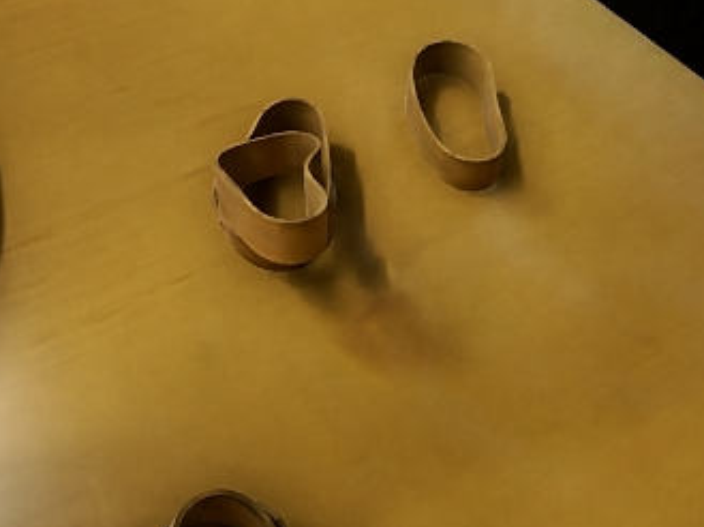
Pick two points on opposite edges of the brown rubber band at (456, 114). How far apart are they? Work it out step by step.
Real size ~ 2.6 cm
Opposite edges: (409, 125), (498, 106)
Size in pixels = sqrt((498 - 409)**2 + (125 - 106)**2) = 91 px
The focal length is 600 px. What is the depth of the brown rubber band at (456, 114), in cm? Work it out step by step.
Distance from the camera = focal length * real size / size in pixels = 600 * 2.6 / 91 = 17.1 cm
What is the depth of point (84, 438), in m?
0.130
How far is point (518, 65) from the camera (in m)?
0.203
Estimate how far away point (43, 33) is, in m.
0.201
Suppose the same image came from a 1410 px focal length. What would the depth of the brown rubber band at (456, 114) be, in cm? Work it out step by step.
Distance from the camera = focal length * real size / size in pixels = 1410 * 2.6 / 91 = 40.3 cm
